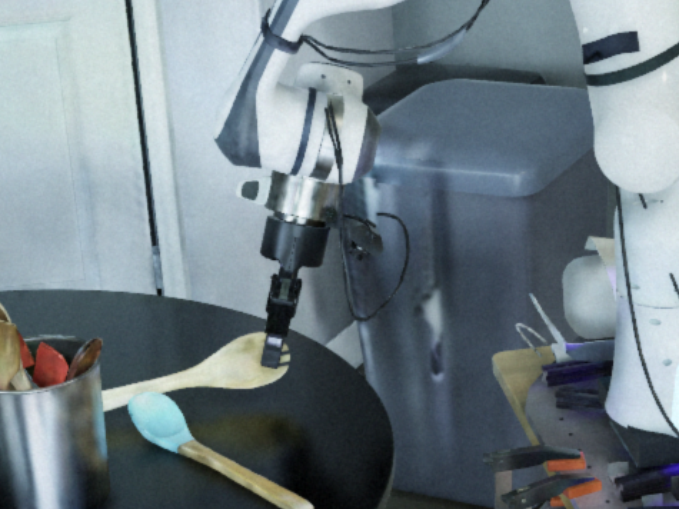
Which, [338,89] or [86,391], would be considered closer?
[86,391]

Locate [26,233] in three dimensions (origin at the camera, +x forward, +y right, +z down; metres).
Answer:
(3.969, -0.633, -0.042)

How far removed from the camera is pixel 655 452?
208.2 cm

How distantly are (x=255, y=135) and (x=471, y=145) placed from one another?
1255mm

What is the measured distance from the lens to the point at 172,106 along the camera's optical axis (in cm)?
385.9

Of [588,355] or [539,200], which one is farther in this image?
[539,200]

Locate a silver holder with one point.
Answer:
[32, 443]

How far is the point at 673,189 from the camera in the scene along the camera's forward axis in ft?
6.773

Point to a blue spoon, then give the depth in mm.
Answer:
(176,438), 2212 mm

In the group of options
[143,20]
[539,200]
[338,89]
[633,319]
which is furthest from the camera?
[143,20]

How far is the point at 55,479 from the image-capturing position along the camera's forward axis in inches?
80.59

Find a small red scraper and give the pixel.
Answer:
(47, 362)

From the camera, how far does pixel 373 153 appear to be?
86.10 inches

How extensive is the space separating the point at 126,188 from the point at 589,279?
1.726 metres

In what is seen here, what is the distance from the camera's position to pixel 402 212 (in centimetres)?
340.4

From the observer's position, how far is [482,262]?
11.056ft

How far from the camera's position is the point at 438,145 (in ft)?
11.070

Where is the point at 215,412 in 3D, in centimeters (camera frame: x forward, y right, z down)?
(229.4, -14.5, 18.4)

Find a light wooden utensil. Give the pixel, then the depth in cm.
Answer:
(236, 372), 231.1 cm

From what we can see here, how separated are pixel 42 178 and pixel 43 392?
1.966 meters

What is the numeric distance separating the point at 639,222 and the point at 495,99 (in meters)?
1.551
